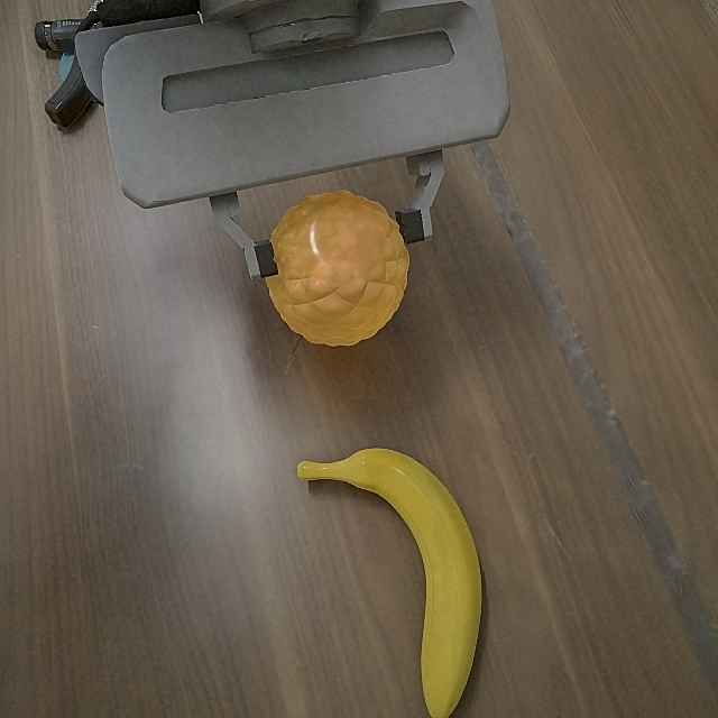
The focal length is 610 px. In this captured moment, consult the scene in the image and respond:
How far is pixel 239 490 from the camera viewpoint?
414 millimetres

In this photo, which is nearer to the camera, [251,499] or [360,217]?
[360,217]

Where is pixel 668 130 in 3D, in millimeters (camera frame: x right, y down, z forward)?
(271, -200, 533)

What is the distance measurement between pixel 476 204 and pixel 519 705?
1.189 ft

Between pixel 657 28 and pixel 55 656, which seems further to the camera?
pixel 657 28

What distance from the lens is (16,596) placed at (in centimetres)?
38.6

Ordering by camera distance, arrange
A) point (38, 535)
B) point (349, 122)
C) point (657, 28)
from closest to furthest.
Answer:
point (349, 122), point (38, 535), point (657, 28)

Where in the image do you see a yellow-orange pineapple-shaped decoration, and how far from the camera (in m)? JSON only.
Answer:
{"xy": [337, 251], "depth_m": 0.318}

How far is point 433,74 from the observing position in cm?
30.2

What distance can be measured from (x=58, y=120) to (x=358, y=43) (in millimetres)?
325

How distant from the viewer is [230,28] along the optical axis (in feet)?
0.901

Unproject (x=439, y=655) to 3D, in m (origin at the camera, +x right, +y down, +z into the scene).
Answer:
(0.046, 0.172, 0.351)

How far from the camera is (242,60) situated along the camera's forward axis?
0.279 meters

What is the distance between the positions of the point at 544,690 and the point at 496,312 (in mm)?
258

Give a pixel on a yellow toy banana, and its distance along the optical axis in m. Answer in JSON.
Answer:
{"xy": [427, 511], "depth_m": 0.377}

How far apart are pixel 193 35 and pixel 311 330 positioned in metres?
0.158

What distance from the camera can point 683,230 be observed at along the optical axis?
49.8 cm

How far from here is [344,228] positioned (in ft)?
1.055

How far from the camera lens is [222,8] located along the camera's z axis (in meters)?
0.265
